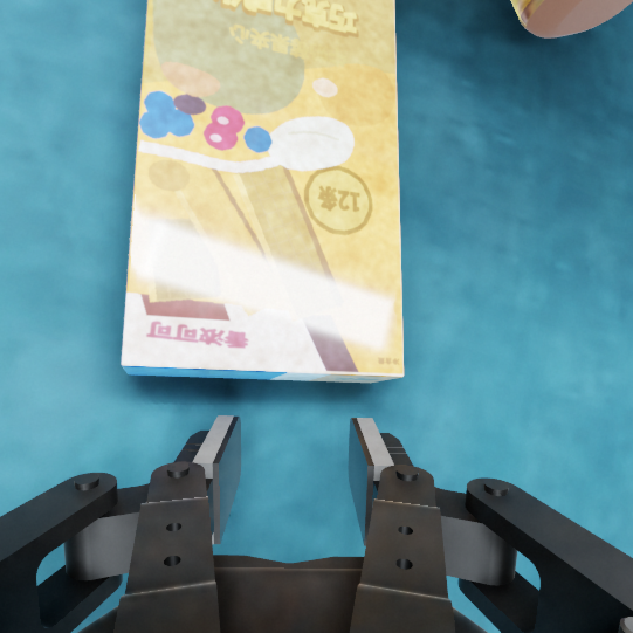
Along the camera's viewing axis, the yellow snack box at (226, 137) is 155 millimeters out.
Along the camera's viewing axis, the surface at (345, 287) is 157 millimeters out.
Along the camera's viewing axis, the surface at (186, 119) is 152 millimeters out.
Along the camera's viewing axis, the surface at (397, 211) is 169 millimeters out.
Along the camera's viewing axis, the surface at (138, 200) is 142 millimeters out.
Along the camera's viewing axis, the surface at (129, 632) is 53 millimeters out.
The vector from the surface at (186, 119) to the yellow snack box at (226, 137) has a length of 13 millimeters.
